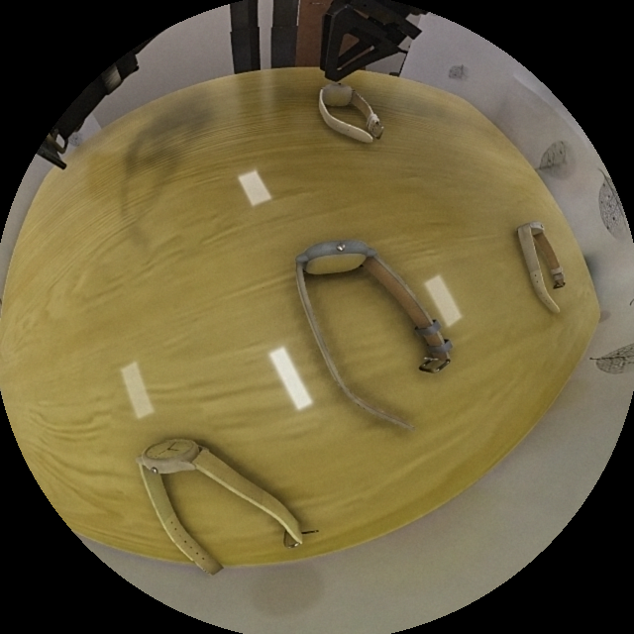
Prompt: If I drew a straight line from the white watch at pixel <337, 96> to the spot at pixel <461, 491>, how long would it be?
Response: 38.2 centimeters

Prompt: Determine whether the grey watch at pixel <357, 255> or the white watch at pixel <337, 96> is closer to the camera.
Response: the grey watch

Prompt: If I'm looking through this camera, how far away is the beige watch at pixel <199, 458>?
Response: 8.0 centimeters

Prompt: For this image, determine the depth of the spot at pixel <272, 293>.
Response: 12.0 centimeters

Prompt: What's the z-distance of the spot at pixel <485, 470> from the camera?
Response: 10.6 centimeters

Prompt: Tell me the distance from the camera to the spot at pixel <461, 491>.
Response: 10.1 centimeters

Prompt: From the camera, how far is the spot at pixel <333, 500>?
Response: 9.7 centimeters

